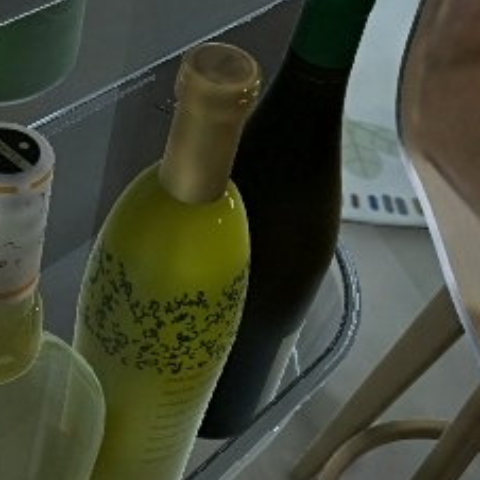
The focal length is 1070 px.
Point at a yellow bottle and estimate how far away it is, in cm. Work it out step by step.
Pixel: (160, 277)
Edges: (87, 264), (243, 303)
Size in pixels = √((243 − 87)² + (303 − 264)²) = 161 px
True size ≈ 6.6 cm
Distance from the camera = focal length × true size ÷ size in pixels = 1070 × 6.6 ÷ 161 = 43.9 cm
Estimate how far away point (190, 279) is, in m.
0.413
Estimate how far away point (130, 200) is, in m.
0.419
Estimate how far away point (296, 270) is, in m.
0.487
